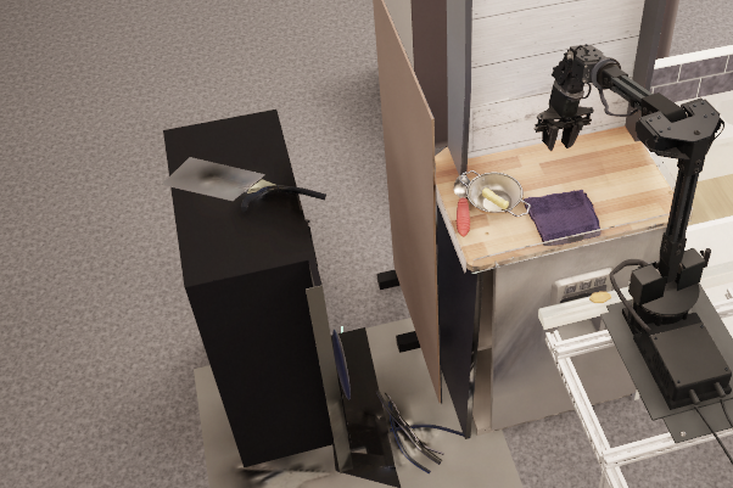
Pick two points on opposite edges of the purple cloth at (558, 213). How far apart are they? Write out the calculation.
Physical size ~ 10.7 cm
Edges: (532, 220), (592, 206)
Size in the image = sqrt((592 - 532)**2 + (220 - 206)**2) = 62 px
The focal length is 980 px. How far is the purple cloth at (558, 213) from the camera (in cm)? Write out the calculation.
Depth = focal length * physical size / size in the image = 980 * 10.7 / 62 = 169.1 cm
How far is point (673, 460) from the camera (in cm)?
203.5
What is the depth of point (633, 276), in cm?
141.5
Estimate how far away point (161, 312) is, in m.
2.29
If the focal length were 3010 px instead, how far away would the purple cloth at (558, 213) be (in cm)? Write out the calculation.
Depth = focal length * physical size / size in the image = 3010 * 10.7 / 62 = 519.5 cm
